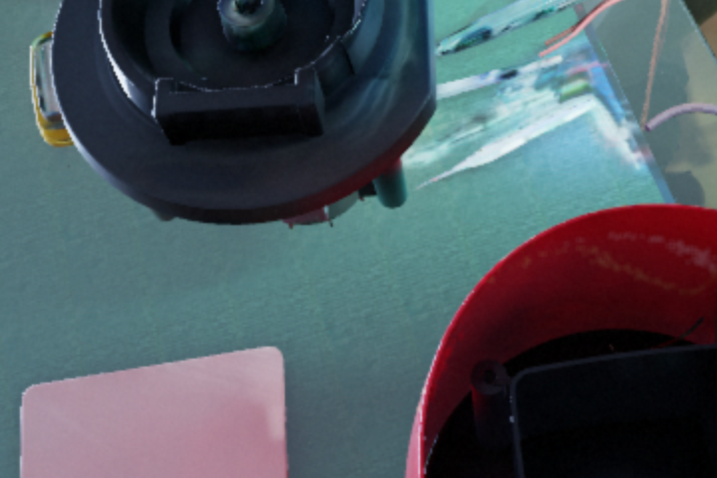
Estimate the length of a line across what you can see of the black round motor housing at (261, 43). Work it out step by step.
Real size: about 16.7 cm
Edge pixels: (51, 43), (436, 43)
Size in pixels = 436 - 51 = 385 px
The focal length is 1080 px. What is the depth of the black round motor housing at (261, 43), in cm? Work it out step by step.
Distance from the camera = focal length * real size / size in pixels = 1080 * 16.7 / 385 = 46.8 cm
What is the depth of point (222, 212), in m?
0.427
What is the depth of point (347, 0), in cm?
45.5
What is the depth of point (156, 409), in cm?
59.0
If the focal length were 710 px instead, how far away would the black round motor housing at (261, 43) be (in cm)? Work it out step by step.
Distance from the camera = focal length * real size / size in pixels = 710 * 16.7 / 385 = 30.8 cm
